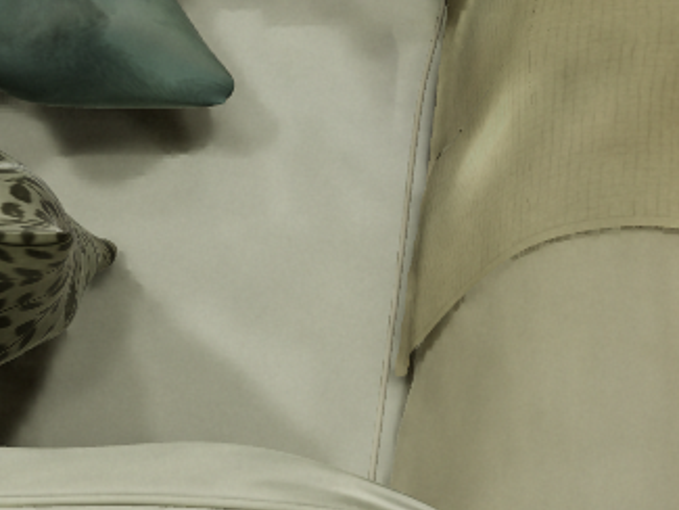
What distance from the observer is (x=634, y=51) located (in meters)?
1.082

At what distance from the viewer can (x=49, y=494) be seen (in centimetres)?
72.0

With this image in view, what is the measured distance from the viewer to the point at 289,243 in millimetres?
1270

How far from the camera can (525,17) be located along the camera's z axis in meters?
1.145

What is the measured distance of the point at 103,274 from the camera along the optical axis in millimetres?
1263

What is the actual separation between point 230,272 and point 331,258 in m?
0.080

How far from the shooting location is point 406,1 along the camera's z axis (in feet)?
4.582

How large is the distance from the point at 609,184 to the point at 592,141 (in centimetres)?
4.1

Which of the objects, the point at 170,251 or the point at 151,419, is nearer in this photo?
the point at 151,419

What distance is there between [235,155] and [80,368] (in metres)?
0.228

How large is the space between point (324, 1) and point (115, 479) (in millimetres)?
748

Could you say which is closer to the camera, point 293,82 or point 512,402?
point 512,402

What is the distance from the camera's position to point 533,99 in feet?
3.603

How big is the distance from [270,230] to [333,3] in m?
0.236

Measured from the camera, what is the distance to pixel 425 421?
1085 mm

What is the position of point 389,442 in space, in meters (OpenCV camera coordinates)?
(0.036, 0.136, 1.167)

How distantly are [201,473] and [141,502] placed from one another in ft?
0.115

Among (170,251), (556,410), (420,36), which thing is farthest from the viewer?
(420,36)

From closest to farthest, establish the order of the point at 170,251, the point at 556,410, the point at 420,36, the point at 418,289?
the point at 556,410, the point at 418,289, the point at 170,251, the point at 420,36

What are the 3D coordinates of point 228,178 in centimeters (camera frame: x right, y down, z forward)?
(-9.1, -6.3, 130.7)

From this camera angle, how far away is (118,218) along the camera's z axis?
4.245 feet

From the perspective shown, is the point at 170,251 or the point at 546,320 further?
the point at 170,251

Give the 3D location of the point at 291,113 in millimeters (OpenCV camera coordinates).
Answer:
(-40, -119, 1332)
